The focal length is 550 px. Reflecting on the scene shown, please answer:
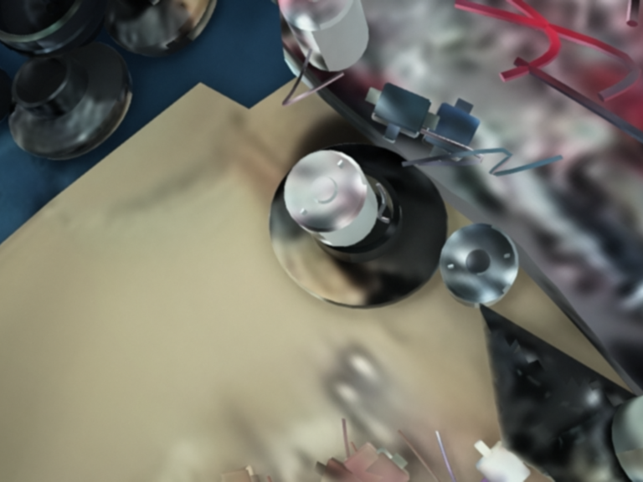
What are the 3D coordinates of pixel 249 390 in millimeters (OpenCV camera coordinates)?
(-26, 54, 204)

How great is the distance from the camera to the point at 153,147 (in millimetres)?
235

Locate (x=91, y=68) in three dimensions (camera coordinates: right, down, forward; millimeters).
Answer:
(-97, -73, 240)

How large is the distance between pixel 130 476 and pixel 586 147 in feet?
0.63

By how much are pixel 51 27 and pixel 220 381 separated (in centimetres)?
14.8

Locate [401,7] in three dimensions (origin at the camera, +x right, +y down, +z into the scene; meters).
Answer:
(0.026, -0.075, 0.177)

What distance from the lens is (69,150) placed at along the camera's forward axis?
0.24 metres

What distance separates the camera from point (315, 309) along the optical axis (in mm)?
204

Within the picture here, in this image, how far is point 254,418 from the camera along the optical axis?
0.20 m

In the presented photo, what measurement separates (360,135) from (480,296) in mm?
81

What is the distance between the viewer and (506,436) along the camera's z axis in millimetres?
152

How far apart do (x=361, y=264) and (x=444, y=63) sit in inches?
2.74

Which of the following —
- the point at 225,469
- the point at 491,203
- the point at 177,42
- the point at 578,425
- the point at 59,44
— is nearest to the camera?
the point at 578,425

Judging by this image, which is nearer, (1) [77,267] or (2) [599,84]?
(2) [599,84]

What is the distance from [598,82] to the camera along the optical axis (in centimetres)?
15.2

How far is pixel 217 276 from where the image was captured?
216 millimetres

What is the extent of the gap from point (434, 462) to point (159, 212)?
0.14m

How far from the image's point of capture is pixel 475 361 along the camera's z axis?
0.19 m

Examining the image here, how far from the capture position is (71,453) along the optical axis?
0.22 m

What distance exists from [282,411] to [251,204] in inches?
3.09

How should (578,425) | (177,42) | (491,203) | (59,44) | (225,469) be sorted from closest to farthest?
1. (578,425)
2. (491,203)
3. (225,469)
4. (59,44)
5. (177,42)

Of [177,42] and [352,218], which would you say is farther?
[177,42]

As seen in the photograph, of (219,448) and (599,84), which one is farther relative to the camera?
(219,448)
